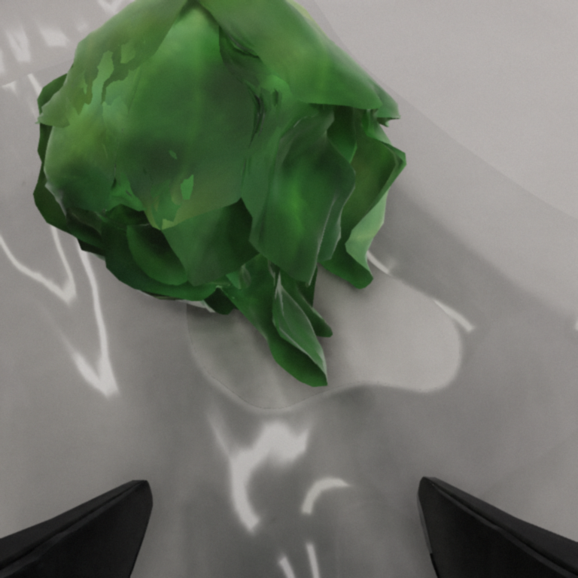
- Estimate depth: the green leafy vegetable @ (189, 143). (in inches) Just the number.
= 4.3
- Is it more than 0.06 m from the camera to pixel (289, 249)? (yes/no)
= yes
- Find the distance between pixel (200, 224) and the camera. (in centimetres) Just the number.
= 10.3
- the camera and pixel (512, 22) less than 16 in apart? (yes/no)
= yes
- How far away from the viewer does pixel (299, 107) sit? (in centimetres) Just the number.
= 10.7
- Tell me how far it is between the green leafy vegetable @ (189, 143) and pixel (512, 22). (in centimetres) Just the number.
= 28.3
